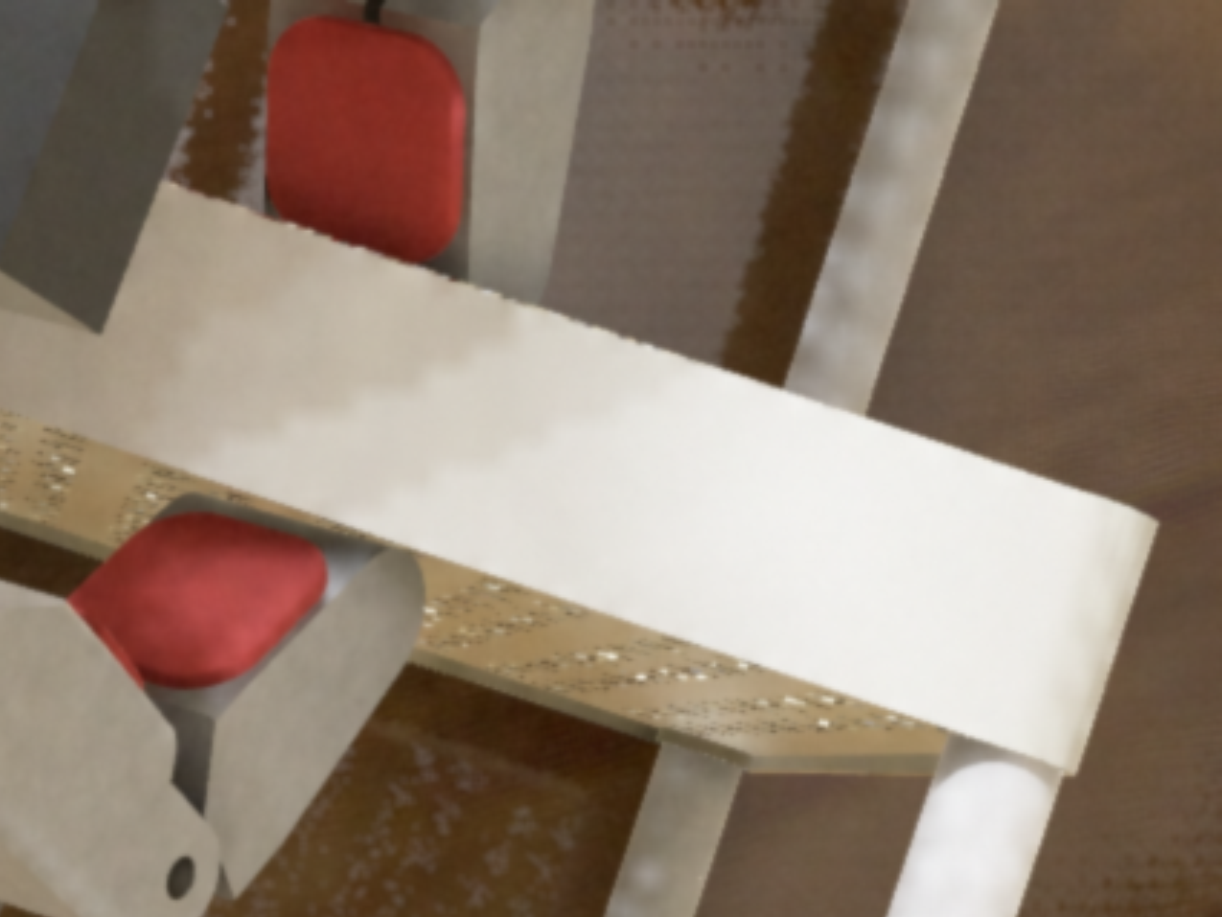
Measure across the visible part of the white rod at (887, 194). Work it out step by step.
True span ≈ 1.6 cm
Edges: (851, 183), (930, 209)
Apparent span = √((930 − 851)² + (209 − 183)²) = 83 px
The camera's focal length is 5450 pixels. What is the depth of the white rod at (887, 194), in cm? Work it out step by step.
Distance = focal length × true span ÷ apparent span = 5450 × 1.6 ÷ 83 = 105.1 cm
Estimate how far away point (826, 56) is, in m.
1.097
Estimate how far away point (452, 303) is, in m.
0.710
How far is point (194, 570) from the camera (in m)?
0.715
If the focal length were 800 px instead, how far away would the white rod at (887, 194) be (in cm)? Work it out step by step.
Distance = focal length × true span ÷ apparent span = 800 × 1.6 ÷ 83 = 15.4 cm
